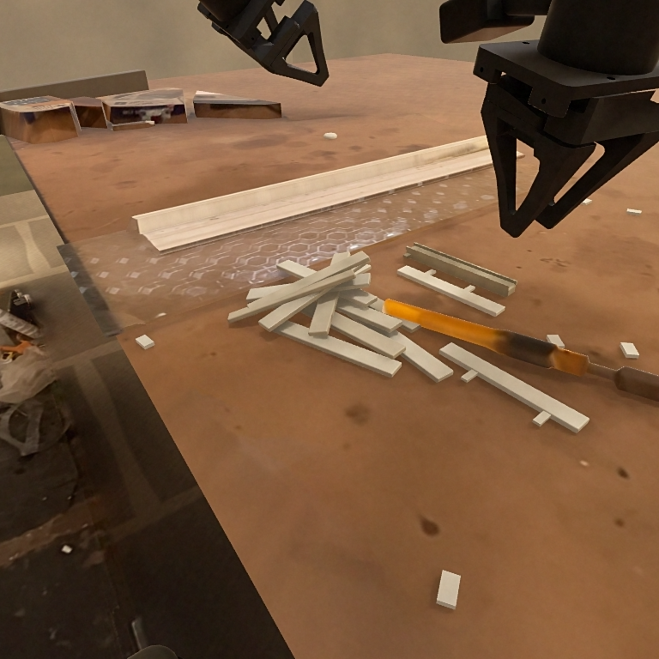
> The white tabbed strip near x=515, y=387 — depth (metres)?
~0.263 metres
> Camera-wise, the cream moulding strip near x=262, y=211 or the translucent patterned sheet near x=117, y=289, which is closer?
The translucent patterned sheet
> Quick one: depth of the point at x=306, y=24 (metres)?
~0.440 metres
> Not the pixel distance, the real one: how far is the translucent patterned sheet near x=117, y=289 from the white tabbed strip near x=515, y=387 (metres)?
~0.279 metres
